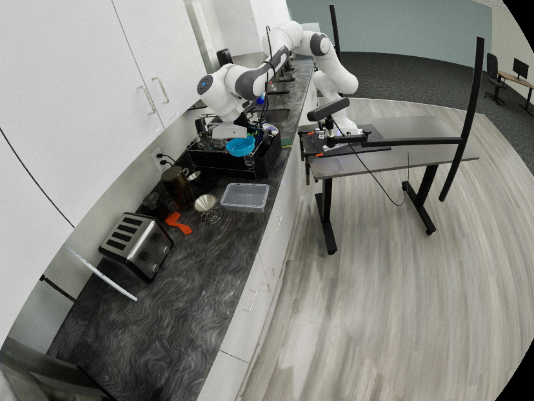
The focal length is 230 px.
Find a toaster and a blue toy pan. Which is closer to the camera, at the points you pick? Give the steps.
Toaster: pixel (135, 256), depth ≈ 75.4 cm
Blue toy pan: pixel (237, 147), depth ≈ 93.0 cm
Comparison: 75.4 < 93.0
Answer: toaster
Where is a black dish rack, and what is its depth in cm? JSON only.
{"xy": [264, 161], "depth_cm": 104.9}
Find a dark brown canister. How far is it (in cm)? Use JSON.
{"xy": [182, 197], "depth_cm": 106.3}
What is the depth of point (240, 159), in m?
1.10
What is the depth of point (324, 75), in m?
0.99
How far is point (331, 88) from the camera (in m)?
1.01
